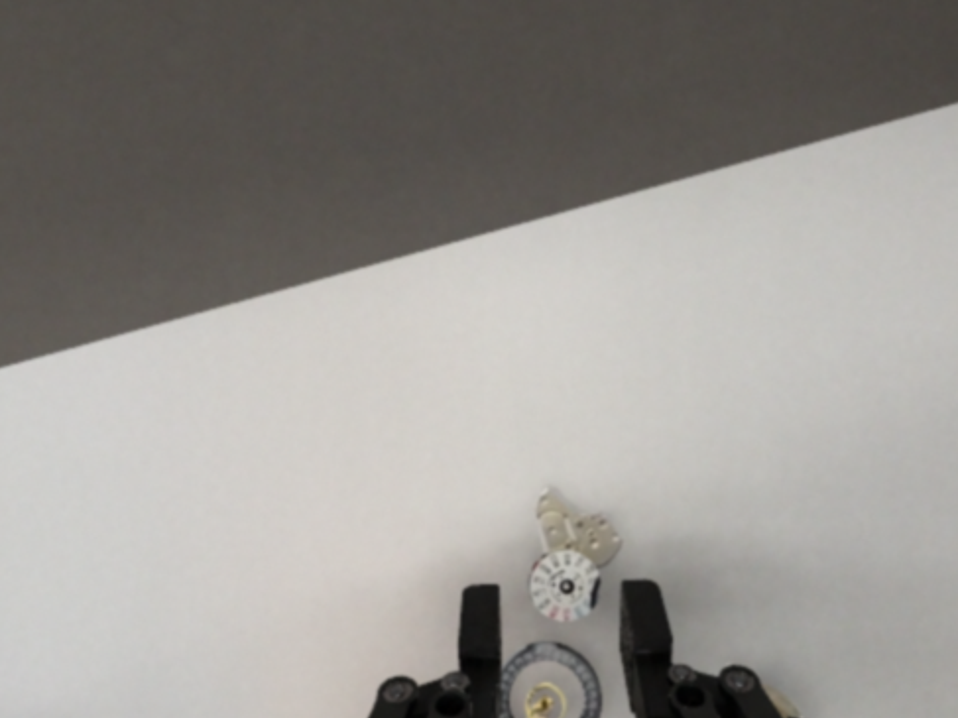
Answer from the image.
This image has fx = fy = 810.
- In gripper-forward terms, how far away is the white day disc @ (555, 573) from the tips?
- 1.9 cm
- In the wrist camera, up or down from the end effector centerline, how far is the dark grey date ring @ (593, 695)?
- Down 2.7 cm
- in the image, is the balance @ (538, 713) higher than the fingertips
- No
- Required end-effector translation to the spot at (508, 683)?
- Left 1.1 cm / down 2.5 cm / forward 1.0 cm
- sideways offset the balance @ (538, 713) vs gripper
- Left 0.5 cm
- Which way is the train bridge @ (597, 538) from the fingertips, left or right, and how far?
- Right 1.0 cm
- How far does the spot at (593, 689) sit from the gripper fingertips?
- 2.9 cm
